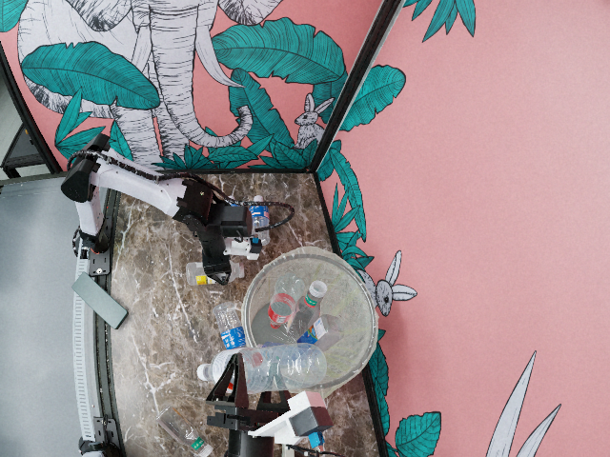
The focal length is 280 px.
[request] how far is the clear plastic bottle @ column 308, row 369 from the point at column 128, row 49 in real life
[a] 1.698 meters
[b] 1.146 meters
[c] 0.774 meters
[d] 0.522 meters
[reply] c
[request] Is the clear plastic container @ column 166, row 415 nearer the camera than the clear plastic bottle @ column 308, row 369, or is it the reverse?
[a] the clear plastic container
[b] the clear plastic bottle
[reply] b
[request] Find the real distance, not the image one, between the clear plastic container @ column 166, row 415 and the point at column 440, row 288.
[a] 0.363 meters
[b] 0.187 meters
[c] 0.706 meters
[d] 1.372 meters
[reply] c
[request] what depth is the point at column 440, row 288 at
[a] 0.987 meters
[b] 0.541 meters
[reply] b
